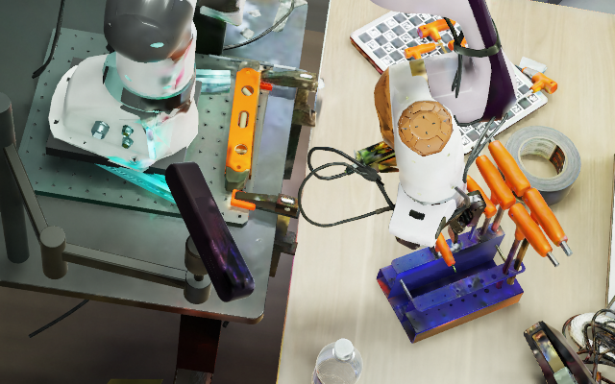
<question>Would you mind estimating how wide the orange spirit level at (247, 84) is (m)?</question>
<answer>The orange spirit level at (247, 84) is roughly 0.04 m across.</answer>
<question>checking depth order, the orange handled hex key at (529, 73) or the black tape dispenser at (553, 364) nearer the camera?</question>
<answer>From the camera's viewpoint, the closer of the orange handled hex key at (529, 73) and the black tape dispenser at (553, 364) is the black tape dispenser.</answer>
